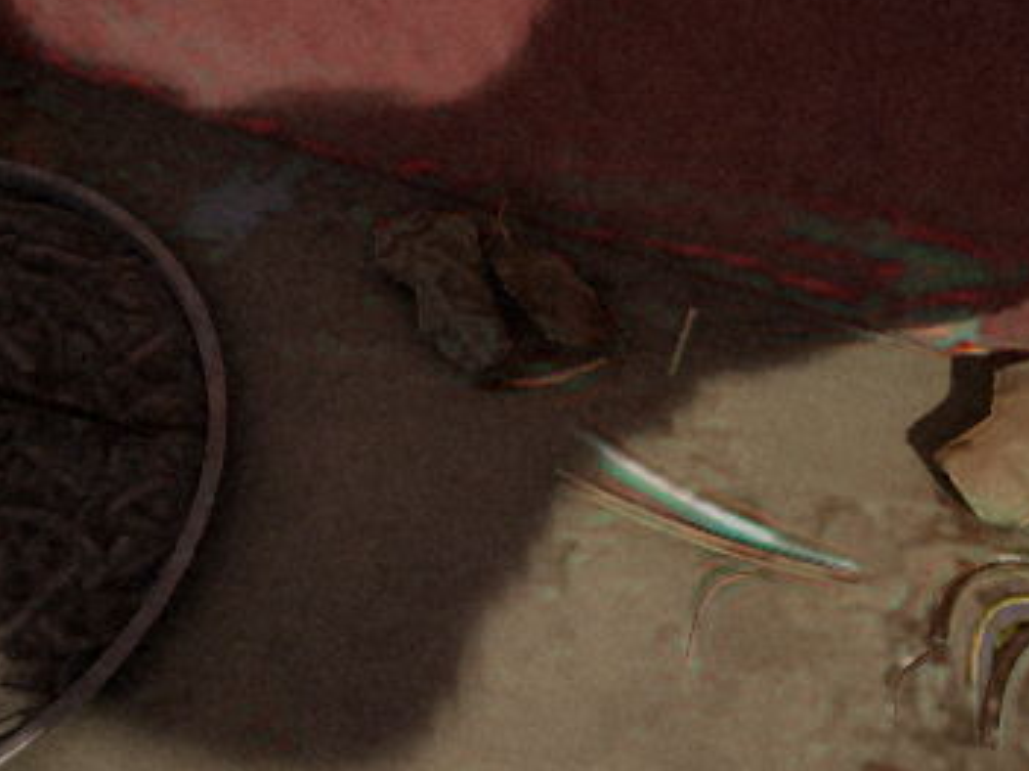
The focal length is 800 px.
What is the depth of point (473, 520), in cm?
20.2
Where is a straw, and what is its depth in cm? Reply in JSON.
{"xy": [795, 567], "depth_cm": 20.4}
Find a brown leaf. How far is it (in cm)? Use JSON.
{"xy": [564, 297], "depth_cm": 21.5}
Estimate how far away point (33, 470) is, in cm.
18.5
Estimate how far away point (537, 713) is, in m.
0.19
